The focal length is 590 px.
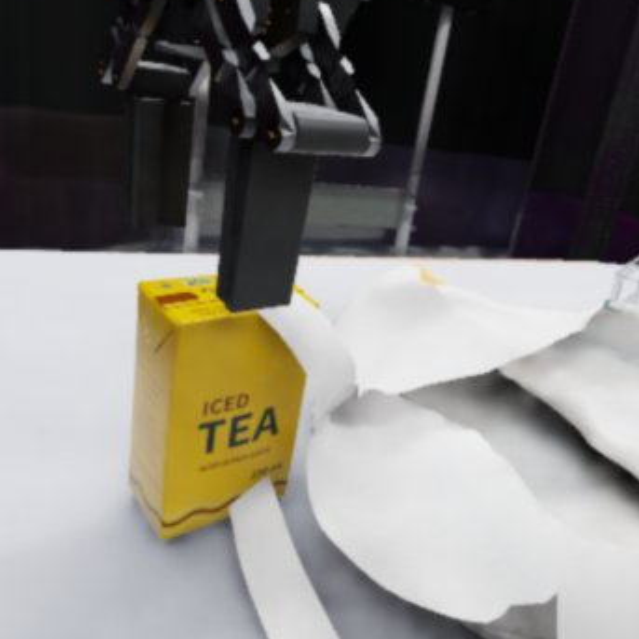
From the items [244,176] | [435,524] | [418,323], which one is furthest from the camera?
[418,323]

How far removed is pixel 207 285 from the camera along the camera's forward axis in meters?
0.25

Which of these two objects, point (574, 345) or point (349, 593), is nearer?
point (349, 593)

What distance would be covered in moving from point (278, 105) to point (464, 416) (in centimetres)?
27.7

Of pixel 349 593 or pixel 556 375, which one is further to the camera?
pixel 556 375

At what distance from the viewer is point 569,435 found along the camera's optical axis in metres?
0.37

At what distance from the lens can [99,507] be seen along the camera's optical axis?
28.2cm

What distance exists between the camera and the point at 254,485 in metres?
0.28

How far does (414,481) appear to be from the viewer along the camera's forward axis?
0.832 ft

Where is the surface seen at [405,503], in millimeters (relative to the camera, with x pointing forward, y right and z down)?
(243, 35, 74)

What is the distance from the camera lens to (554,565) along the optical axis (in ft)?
0.72

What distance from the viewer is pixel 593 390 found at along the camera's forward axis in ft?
1.11

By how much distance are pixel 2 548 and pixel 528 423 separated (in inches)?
11.17

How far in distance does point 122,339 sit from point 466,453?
25.7cm

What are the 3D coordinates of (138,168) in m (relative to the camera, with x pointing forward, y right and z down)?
(0.245, -0.074, -0.062)

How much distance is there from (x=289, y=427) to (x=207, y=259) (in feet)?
1.10

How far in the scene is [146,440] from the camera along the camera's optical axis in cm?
26.0
